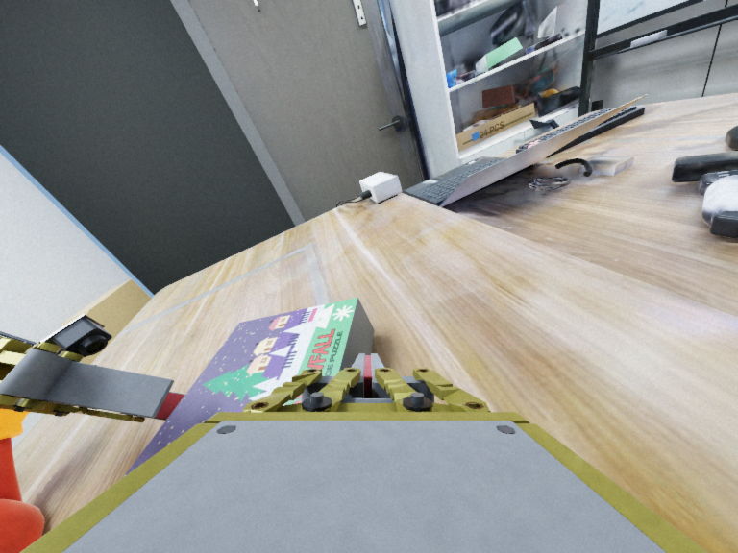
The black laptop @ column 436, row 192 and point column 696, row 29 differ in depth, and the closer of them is the black laptop @ column 436, row 192.
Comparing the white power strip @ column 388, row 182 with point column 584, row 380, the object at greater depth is the white power strip @ column 388, row 182.
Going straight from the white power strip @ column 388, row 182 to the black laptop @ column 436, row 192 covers 0.136 m.
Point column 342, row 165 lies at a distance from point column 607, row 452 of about 1.931 m.
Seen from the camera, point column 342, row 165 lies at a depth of 1.823 m.
